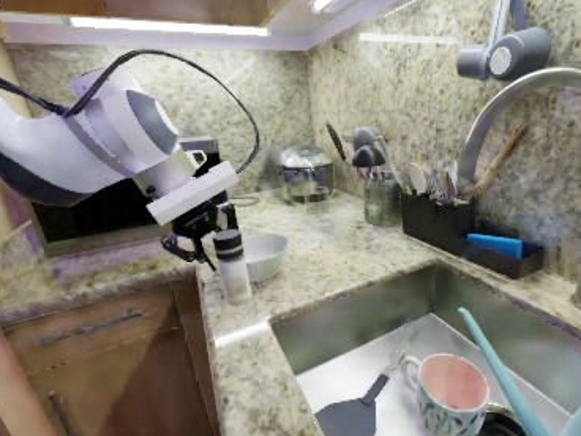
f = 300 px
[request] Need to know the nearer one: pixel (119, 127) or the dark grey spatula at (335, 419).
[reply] pixel (119, 127)
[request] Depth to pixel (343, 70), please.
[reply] approx. 103.0 cm
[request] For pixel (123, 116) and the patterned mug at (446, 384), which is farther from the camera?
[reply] the patterned mug at (446, 384)
